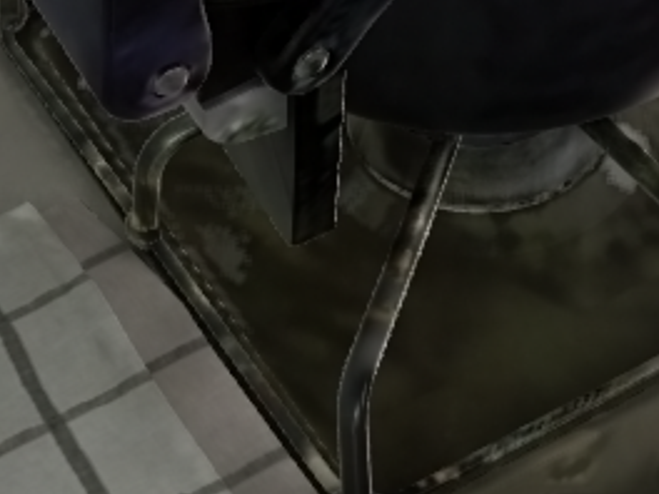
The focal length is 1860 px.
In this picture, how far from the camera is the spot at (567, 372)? around 486 mm
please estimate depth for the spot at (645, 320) around 497 mm
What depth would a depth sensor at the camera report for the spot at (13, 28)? around 552 mm
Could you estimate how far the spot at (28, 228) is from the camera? around 497 mm
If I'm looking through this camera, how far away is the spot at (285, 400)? around 459 mm
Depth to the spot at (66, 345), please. around 469 mm
